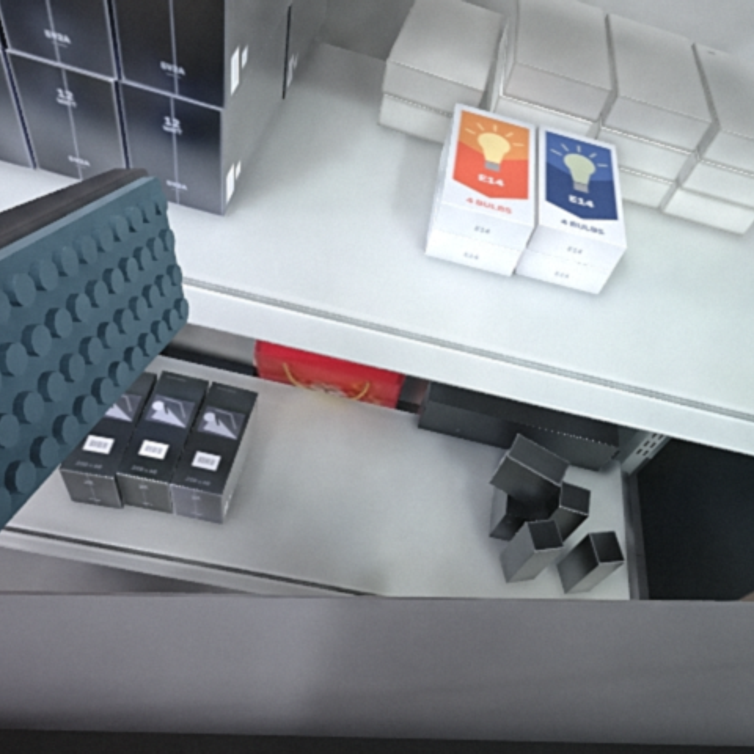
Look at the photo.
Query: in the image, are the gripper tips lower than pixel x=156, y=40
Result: Yes.
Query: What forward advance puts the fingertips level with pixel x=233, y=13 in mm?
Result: Roughly 380 millimeters.
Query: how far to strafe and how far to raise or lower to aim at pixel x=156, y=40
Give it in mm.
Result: Left 202 millimeters, then up 15 millimeters.
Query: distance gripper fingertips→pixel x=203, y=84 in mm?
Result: Roughly 426 millimeters.
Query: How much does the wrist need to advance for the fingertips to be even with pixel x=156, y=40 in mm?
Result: Roughly 378 millimeters.
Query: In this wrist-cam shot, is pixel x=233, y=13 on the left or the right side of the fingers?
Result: Left.
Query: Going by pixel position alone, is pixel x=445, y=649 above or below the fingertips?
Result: Below.
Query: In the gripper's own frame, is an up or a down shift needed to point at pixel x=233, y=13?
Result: Up.
